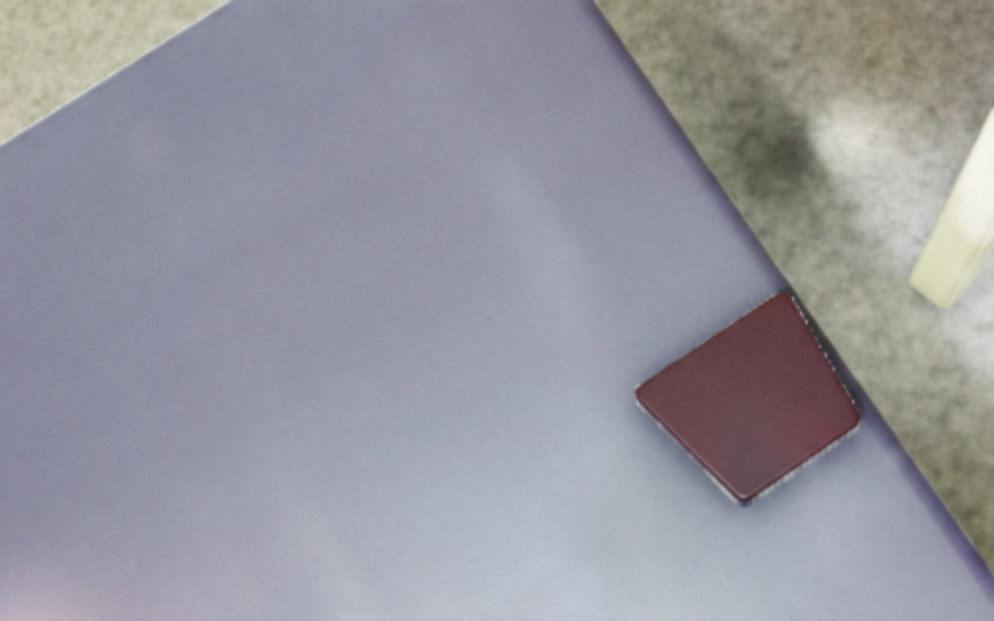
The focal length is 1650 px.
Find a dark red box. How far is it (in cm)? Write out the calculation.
Location: (740, 394)
Edge pixels: (684, 452), (826, 357)
Span in pixels = sqrt((826 - 684)^2 + (452 - 357)^2) = 171 px
True span: about 7.3 cm
Distance = focal length * true span / span in pixels = 1650 * 7.3 / 171 = 70.4 cm
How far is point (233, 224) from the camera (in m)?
0.787
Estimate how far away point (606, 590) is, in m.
0.717
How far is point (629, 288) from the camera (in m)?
0.748
